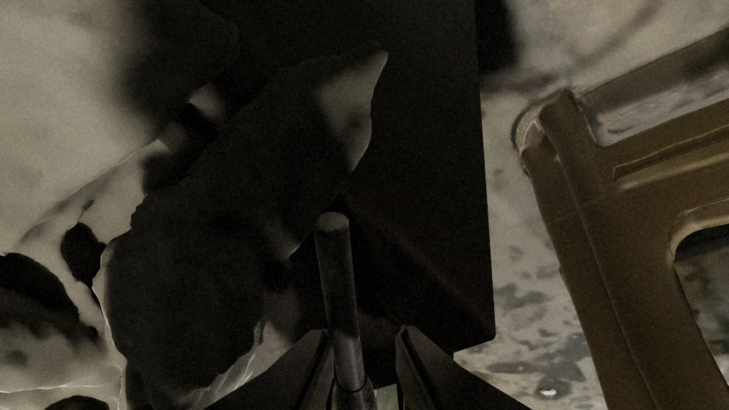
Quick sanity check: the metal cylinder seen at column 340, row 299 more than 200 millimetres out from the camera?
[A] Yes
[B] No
B

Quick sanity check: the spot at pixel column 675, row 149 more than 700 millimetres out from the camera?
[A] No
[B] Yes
A

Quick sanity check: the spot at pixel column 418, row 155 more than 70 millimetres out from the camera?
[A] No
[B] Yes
B

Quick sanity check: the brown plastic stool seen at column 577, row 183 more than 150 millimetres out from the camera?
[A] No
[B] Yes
B

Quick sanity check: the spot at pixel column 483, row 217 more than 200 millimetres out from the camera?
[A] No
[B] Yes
A

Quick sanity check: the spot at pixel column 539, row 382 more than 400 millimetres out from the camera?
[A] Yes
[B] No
A

